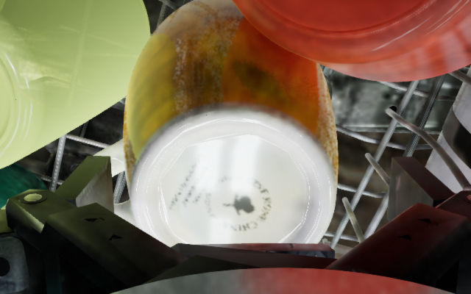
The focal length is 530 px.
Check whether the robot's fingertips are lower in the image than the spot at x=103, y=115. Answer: Yes
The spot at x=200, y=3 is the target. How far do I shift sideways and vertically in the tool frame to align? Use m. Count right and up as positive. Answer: (-0.019, 0.055)
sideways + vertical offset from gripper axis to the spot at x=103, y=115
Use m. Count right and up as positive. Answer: (-0.112, -0.034)
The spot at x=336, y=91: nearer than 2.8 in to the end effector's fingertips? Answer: No
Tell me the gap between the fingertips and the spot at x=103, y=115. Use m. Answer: 0.280
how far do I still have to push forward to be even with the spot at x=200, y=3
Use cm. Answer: 6.1
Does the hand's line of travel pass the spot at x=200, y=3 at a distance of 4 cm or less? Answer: No
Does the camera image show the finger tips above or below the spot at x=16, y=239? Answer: Above
